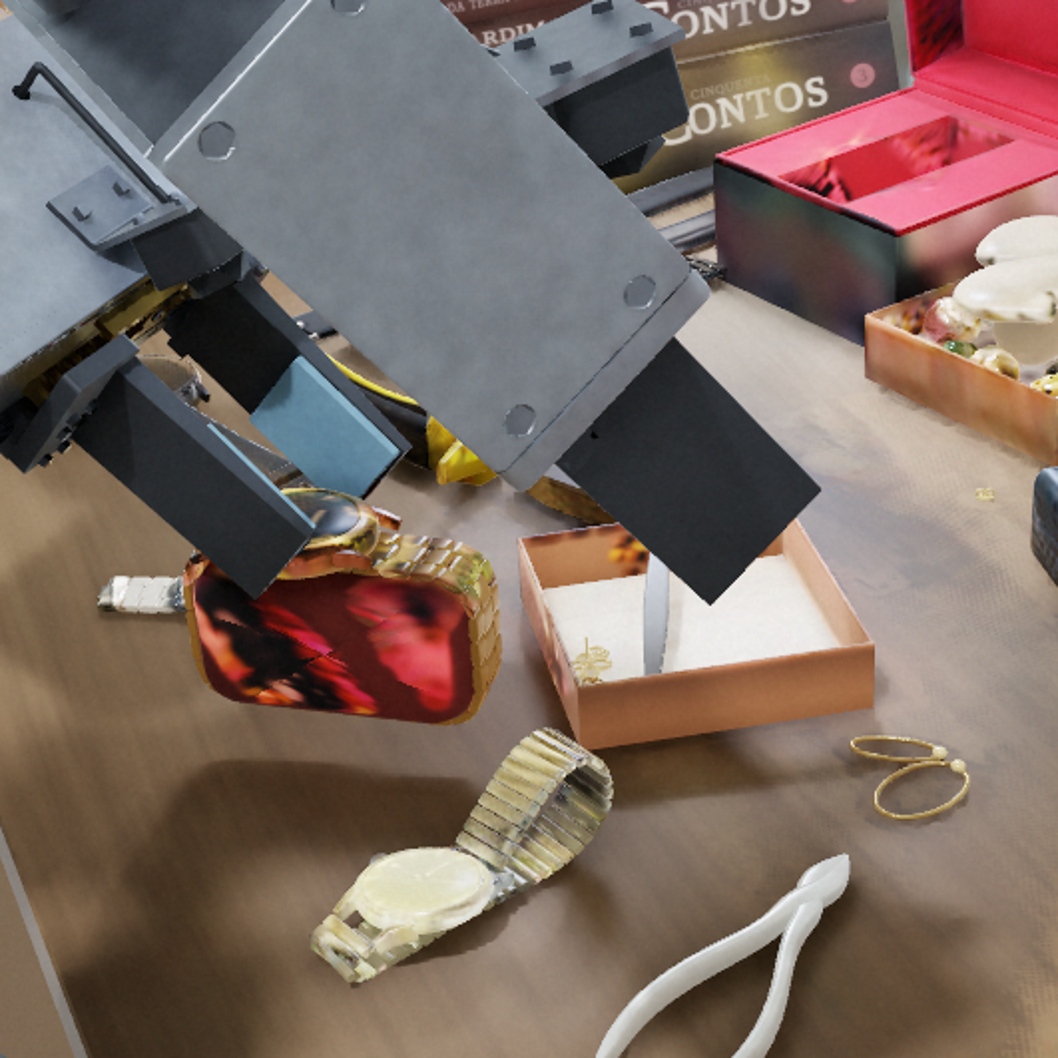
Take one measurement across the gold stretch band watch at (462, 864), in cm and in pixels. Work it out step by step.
Physical size ~ 9.0 cm
Endpoints: (333, 965), (599, 759)
Size in the image = sqrt((599 - 333)**2 + (965 - 759)**2) = 336 px
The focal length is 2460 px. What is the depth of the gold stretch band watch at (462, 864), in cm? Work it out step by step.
Depth = focal length * physical size / size in the image = 2460 * 9.0 / 336 = 65.9 cm
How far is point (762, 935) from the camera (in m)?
0.605
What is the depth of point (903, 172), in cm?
94.9
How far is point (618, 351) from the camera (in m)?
0.377
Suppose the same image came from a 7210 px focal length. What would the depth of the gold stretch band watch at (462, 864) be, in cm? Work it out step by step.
Depth = focal length * physical size / size in the image = 7210 * 9.0 / 336 = 193.1 cm
